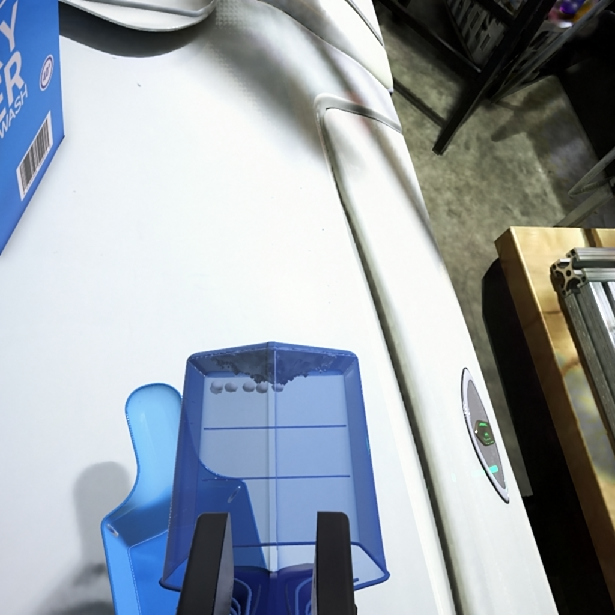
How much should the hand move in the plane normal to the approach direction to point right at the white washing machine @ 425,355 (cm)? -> The sideways and vertical offset from the gripper's axis to the white washing machine @ 425,355 is 8.6 cm to the right and 10.6 cm down.
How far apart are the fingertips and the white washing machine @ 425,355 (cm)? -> About 28.4 cm from the white washing machine @ 425,355.
